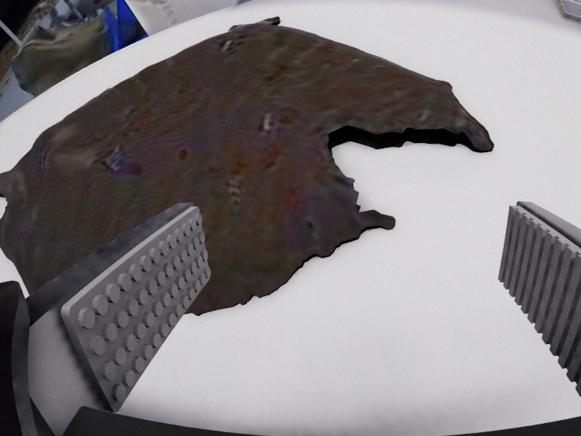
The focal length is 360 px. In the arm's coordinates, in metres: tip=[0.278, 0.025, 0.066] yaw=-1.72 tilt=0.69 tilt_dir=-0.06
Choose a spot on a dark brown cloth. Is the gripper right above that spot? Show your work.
Dark brown cloth: pixel (255, 125)
Spot straight below the gripper: (367, 293)
Error right in the picture: about -0.073 m
Error up in the picture: about 0.112 m
Picture right, in the arm's axes = (cos(yaw), sin(yaw)) = (cos(-1.72), sin(-1.72)) = (-0.149, -0.989)
Picture up, in the arm's axes = (-sin(yaw), cos(yaw)) = (0.989, -0.149)
Move = error right * picture right + error up * picture up = -0.073 * (-0.149, -0.989) + 0.112 * (0.989, -0.149) = (0.122, 0.056) m
Target = tip + move = (0.278, 0.025) + (0.122, 0.056) = (0.400, 0.081) m
Length of the move = sqrt(0.122^2 + 0.056^2) = 0.134 m
Lined up (within 0.02 m)? 0.134 >= 0.02, so no
